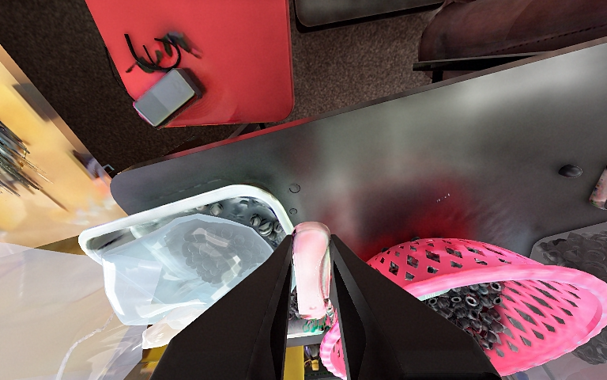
Can you tell how far the small grey box located at column 167, row 98 is from the camera? Give it in inches.
Answer: ~15.2 inches
Roughly how far is the pink basket located at column 587, row 321 from the small grey box located at column 167, row 98 in the actual scene? Give it in inches.
Answer: ~27.3 inches
Between the point at column 260, row 157 and the point at column 262, row 325, how far is it? Give it in inches.
Answer: ~6.9 inches
Which one is more distant from the lens: the point at column 286, row 134 or the point at column 262, row 325?
Answer: The point at column 286, row 134
Tell me if the pink basket located at column 587, row 321 is beyond 4 inches from the camera. Yes or no?
Answer: Yes
how far apart the point at column 276, row 164 and the point at column 286, row 134
Give it in inches.
Answer: ~1.4 inches
